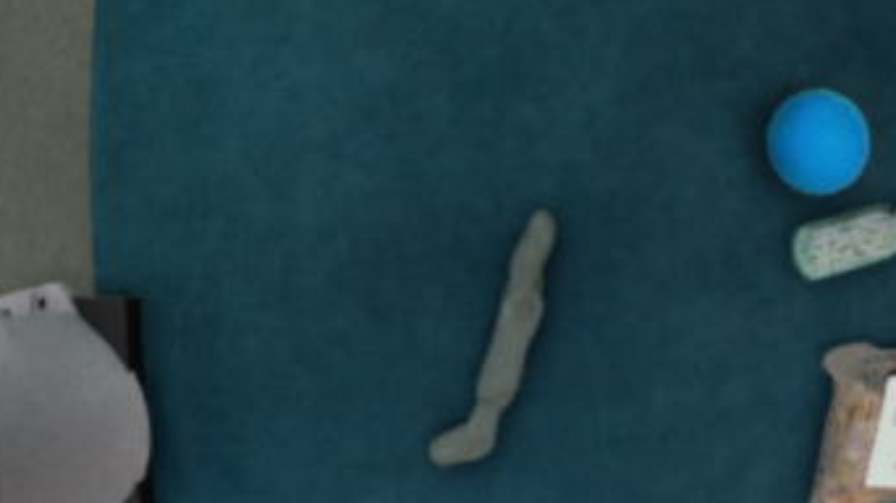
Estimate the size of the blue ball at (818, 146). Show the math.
Physical span ~ 6.0 cm
Opposite edges: (818, 89), (818, 193)
Span in the image = 193 - 89 = 104 px
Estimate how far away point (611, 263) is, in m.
0.44
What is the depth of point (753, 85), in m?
0.45
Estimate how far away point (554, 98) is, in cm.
44.9
